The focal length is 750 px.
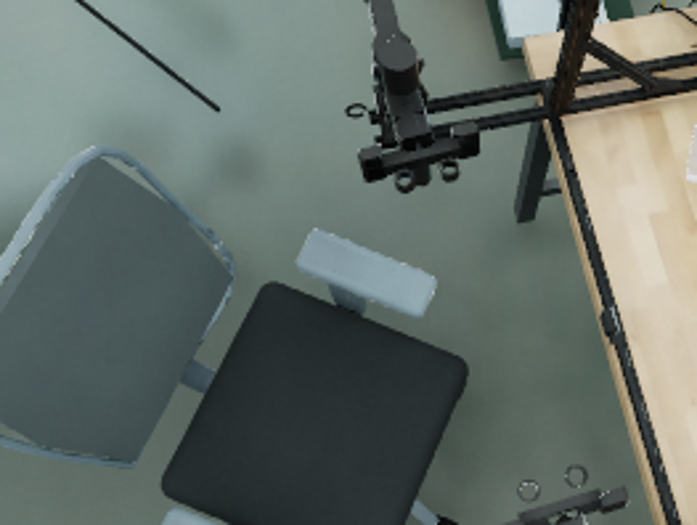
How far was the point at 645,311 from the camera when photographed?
4.157 ft

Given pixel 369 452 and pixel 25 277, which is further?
pixel 369 452

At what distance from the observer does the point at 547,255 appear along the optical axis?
2.105 m

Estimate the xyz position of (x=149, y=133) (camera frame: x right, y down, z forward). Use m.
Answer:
(-0.539, -0.355, 2.381)

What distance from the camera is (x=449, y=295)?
210.0cm

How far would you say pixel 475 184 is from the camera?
220.9cm

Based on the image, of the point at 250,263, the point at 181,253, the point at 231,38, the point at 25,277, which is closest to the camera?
the point at 25,277

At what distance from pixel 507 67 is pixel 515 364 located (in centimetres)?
92.9

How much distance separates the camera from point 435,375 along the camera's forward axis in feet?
5.047

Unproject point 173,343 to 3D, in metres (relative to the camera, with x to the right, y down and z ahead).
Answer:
(-0.311, 0.155, 1.491)

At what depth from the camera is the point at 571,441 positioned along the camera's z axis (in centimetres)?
191.3

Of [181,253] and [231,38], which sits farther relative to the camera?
[231,38]

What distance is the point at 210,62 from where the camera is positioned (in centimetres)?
244.4

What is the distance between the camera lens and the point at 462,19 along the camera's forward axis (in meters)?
2.406

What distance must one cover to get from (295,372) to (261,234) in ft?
2.389

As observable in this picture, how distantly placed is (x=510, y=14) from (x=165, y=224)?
1.346 m

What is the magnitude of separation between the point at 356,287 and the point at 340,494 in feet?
1.351

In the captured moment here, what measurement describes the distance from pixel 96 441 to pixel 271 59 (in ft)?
4.604

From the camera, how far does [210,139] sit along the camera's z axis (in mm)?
2354

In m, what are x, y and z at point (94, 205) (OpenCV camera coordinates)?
(-0.342, -0.073, 1.175)

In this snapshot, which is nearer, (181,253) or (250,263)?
(181,253)

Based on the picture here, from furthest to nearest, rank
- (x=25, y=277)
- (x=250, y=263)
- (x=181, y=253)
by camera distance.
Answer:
1. (x=250, y=263)
2. (x=181, y=253)
3. (x=25, y=277)

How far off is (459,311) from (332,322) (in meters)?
0.582
